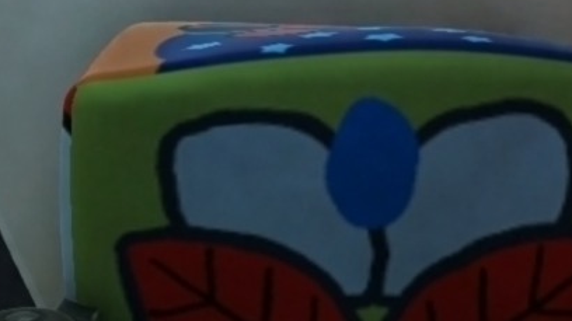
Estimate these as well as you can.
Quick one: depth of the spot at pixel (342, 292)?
Roughly 5.9 inches
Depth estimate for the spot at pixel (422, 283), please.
Roughly 5.9 inches
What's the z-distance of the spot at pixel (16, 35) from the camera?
Roughly 8.8 inches
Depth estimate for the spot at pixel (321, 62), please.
Roughly 5.8 inches
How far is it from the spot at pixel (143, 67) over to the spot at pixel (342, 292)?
Roughly 1.6 inches
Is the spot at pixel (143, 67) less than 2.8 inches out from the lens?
No
